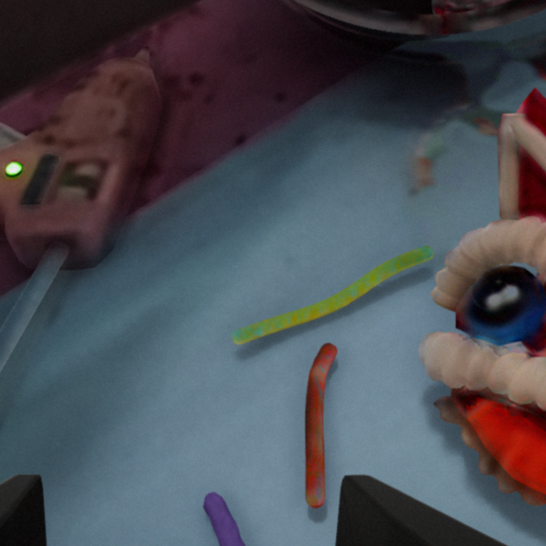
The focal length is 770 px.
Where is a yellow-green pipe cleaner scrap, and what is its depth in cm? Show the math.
Position in the image: (308, 311)
Edge pixels: (235, 343), (433, 252)
Span in pixels = √((433 - 235)² + (343 - 252)²) = 218 px
Physical span ≈ 6.8 cm
Depth = focal length · physical span / span in pixels = 770 · 6.8 / 218 = 24.0 cm
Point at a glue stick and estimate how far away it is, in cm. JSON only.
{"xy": [41, 280], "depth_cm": 26.4}
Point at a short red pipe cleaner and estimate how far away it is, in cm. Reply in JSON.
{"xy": [311, 471], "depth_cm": 21.1}
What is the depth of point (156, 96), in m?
0.316
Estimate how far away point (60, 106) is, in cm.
30.6
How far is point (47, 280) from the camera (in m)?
0.266
